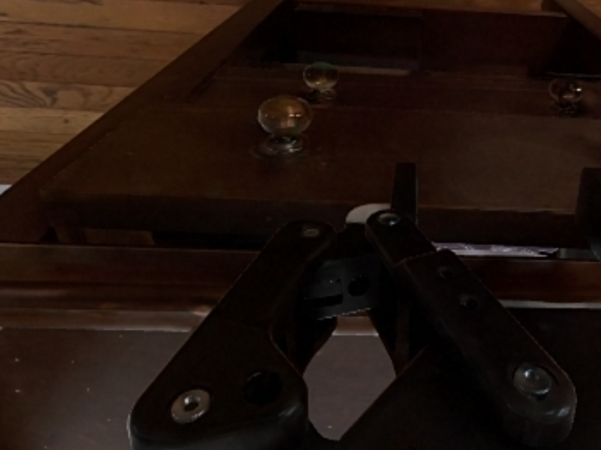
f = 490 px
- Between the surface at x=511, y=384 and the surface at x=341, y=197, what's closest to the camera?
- The surface at x=511, y=384
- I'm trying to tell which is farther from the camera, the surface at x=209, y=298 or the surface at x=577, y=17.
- The surface at x=577, y=17
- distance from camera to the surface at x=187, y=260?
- Approximately 0.209 m
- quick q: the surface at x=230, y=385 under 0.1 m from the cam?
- Yes
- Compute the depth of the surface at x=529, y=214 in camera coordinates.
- Approximately 0.201 m
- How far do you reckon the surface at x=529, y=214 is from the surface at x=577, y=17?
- Approximately 0.489 m
